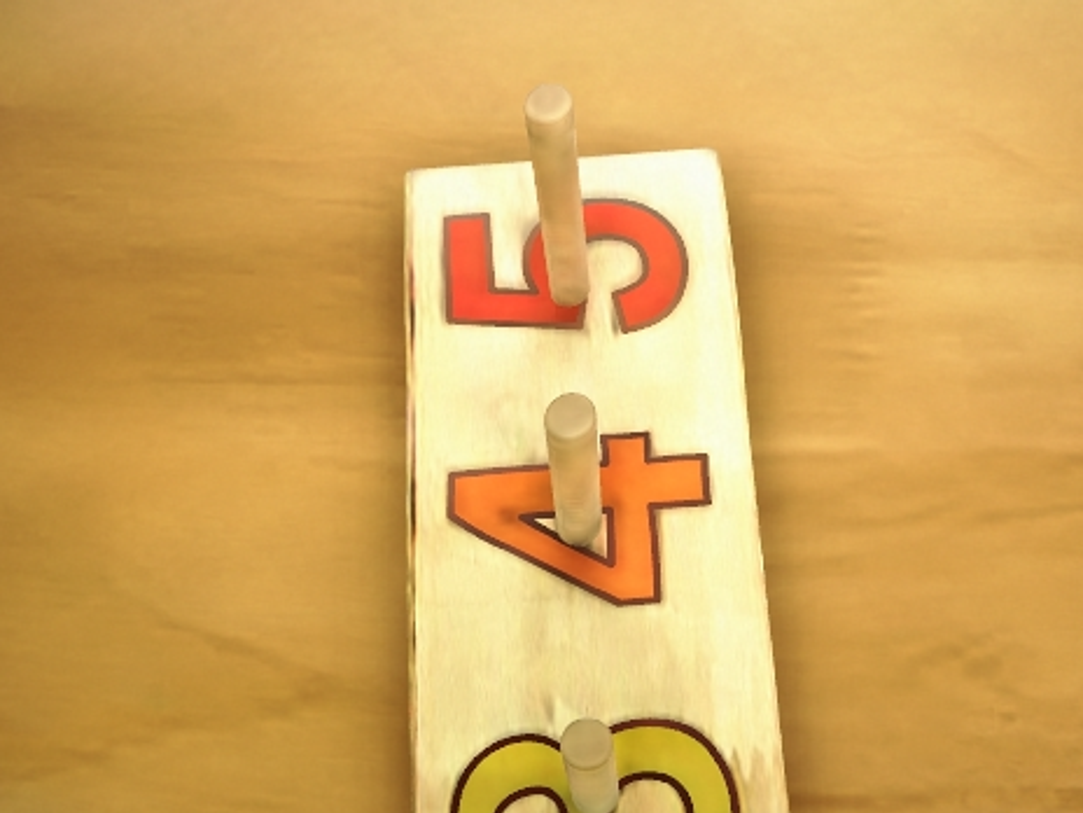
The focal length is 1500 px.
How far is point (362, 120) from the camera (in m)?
0.278
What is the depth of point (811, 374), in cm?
25.5
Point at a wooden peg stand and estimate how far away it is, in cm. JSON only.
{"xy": [573, 459], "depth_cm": 20.1}
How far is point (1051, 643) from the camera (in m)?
0.236
